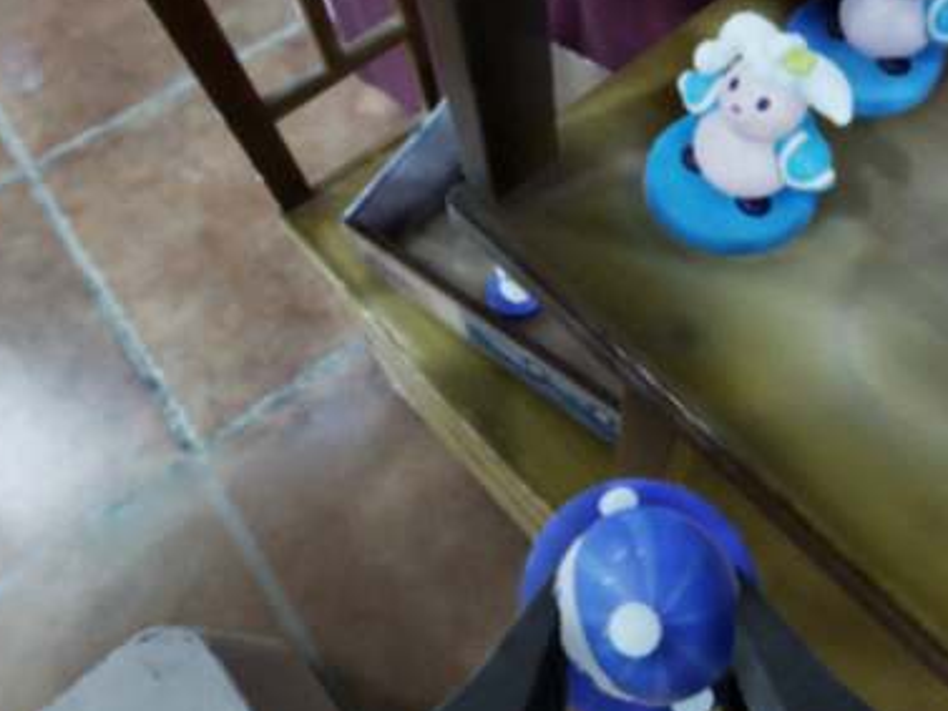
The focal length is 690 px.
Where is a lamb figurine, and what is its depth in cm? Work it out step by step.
Location: (758, 172)
Opposite edges: (707, 253), (795, 33)
Span in pixels = sqrt((795 - 707)**2 + (253 - 33)**2) = 237 px
Actual span ~ 5.2 cm
Distance from the camera = focal length * actual span / span in pixels = 690 * 5.2 / 237 = 15.1 cm
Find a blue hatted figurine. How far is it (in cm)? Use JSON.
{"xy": [632, 631], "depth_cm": 8.0}
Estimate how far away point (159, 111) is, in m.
1.12
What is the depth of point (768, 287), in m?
0.17
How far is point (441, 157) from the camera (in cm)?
53.6
